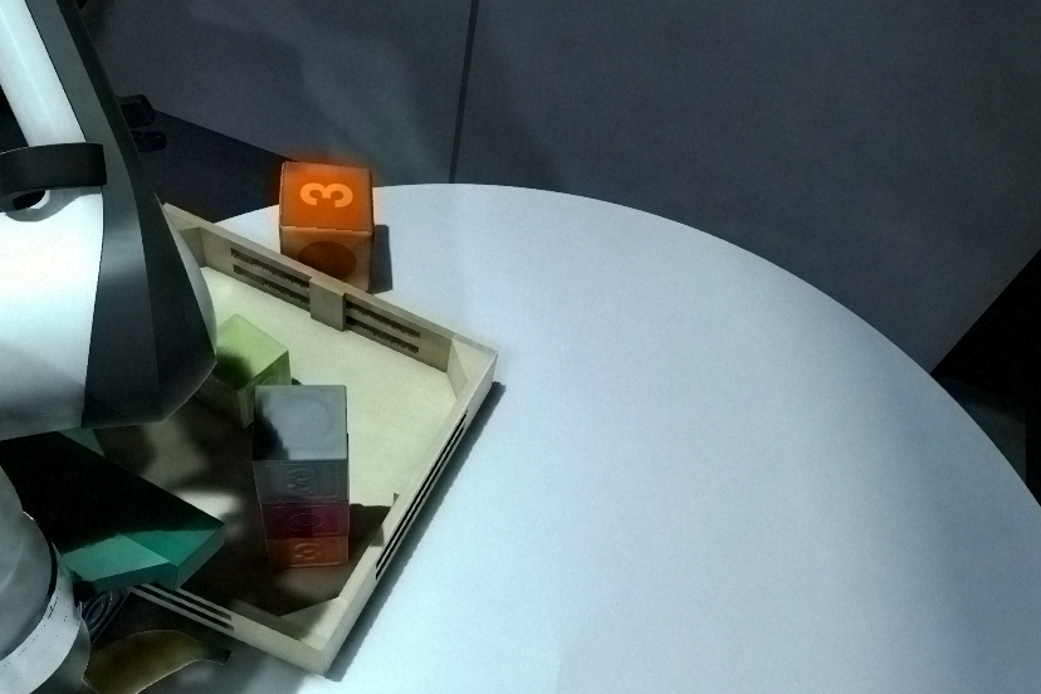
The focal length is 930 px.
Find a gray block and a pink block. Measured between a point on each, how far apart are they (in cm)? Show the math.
Gray block: pixel (311, 453), depth ≈ 54.9 cm
Pink block: pixel (337, 512), depth ≈ 60.9 cm
Offset in the image plane ≈ 4.1 cm
Depth offset = 60.9 - 54.9 = 6.0 cm
Straight-line distance = √(offset in the image plane² + depth offset²) = √(4.1² + 6.0²) = 7.3 cm
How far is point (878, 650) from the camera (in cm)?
76.1
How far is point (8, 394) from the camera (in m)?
0.37
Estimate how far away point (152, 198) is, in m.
0.39
